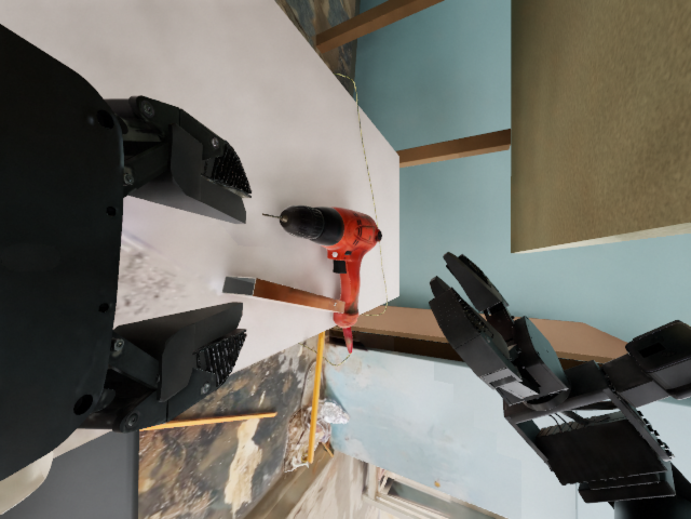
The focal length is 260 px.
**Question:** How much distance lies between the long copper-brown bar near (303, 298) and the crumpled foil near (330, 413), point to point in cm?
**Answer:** 123.5

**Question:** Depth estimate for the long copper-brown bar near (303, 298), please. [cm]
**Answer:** 32.4

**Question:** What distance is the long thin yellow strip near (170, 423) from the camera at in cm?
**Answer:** 71.9

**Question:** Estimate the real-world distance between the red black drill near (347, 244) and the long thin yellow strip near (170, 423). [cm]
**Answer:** 75.4

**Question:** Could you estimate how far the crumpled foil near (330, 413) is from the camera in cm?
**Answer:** 131.7

